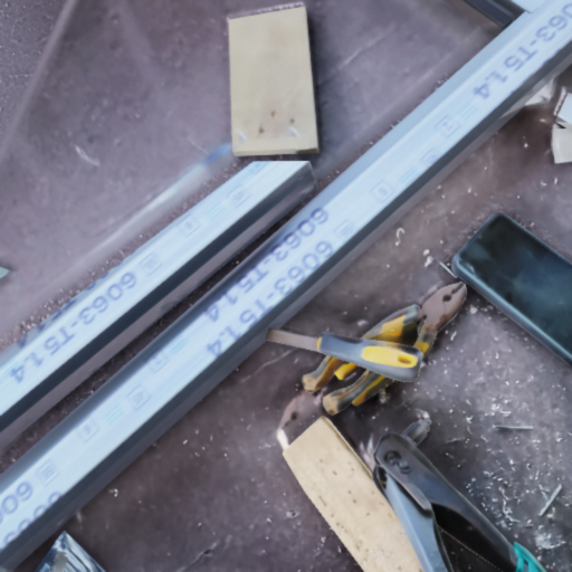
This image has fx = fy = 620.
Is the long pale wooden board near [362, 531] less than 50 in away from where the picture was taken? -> Yes.
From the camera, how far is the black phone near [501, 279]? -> Approximately 25.7 in.
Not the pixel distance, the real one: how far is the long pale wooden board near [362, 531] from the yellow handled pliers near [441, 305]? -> Approximately 9.5 in.
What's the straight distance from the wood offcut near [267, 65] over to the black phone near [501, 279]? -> Approximately 15.5 in.
